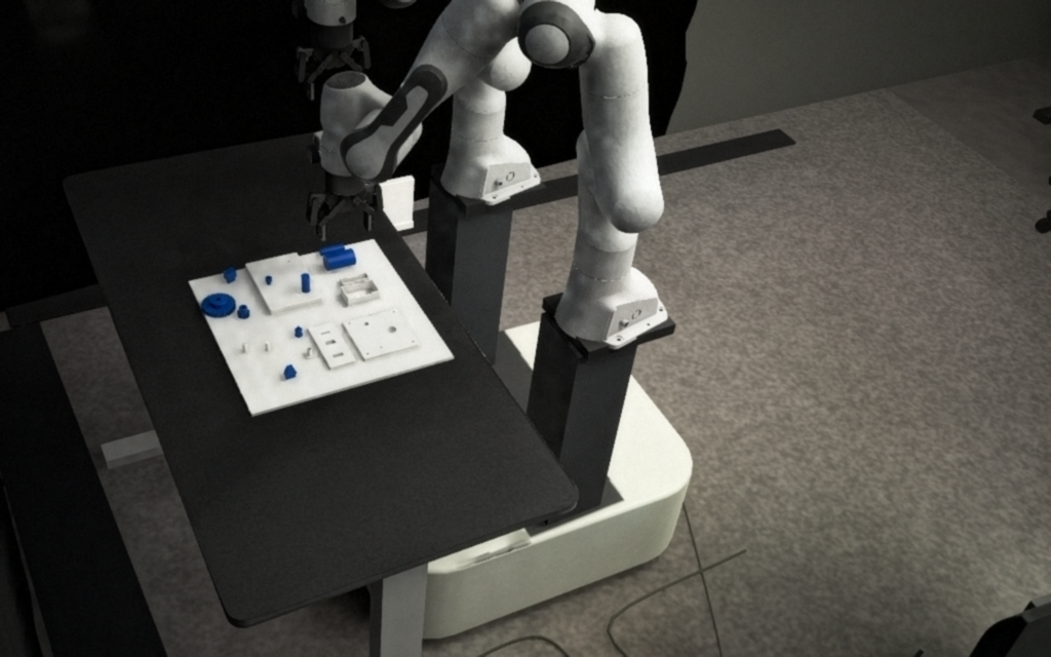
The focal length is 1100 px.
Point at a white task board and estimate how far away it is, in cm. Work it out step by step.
Pixel: (342, 353)
Edge pixels: (219, 348), (411, 293)
Apparent size = √((411 − 219)² + (348 − 293)²) = 200 px
True size ≈ 38.2 cm
Distance = focal length × true size / apparent size = 1100 × 38.2 / 200 = 210.1 cm
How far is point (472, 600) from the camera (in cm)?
241.9
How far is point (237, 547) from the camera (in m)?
1.68
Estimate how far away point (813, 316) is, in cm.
354.1
